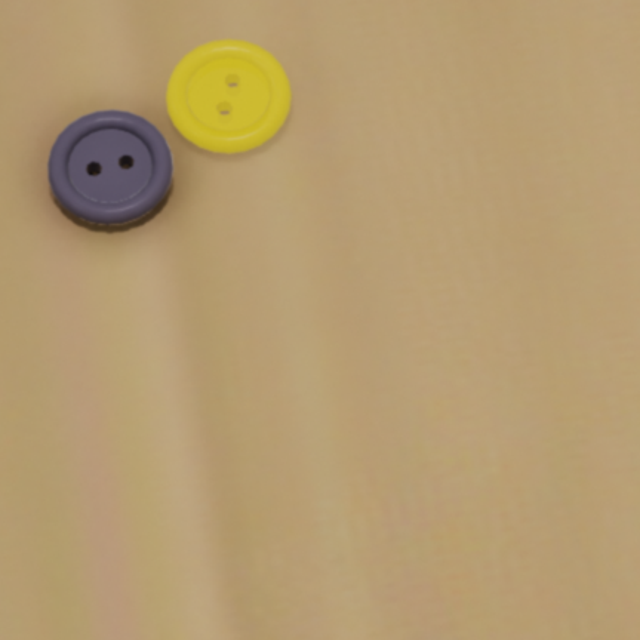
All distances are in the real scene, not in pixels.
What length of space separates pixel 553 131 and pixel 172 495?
0.050 m

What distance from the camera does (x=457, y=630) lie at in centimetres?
40.2

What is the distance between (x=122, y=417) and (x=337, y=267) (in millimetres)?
24

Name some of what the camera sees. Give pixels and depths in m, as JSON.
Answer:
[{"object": "greyish purple button", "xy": [77, 157], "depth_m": 0.420}, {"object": "yellow button", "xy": [264, 98], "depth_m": 0.422}]

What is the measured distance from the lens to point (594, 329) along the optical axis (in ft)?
1.360

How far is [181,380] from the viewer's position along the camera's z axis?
1.354 feet

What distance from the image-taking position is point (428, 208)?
0.420 metres

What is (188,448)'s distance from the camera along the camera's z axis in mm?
410

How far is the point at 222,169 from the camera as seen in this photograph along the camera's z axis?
42.2cm

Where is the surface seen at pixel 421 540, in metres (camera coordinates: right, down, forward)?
(0.009, 0.019, 0.406)

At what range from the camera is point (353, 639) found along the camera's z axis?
1.318ft

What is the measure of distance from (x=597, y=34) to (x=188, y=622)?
70 millimetres

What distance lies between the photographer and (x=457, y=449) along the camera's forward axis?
40.9cm

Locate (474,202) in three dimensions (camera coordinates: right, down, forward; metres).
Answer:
(0.014, -0.011, 0.420)
